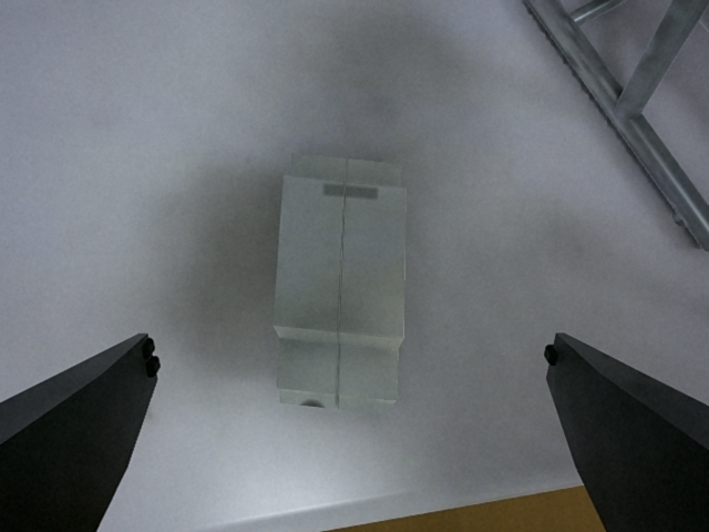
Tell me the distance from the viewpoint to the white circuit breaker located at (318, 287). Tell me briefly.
Approximately 11.5cm.

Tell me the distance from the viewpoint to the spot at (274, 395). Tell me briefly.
Approximately 16.0cm.

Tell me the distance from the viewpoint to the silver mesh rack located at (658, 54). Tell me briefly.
Approximately 14.1cm.

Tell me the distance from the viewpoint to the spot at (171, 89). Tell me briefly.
Approximately 17.9cm.

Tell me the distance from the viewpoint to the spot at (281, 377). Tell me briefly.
Approximately 12.3cm.

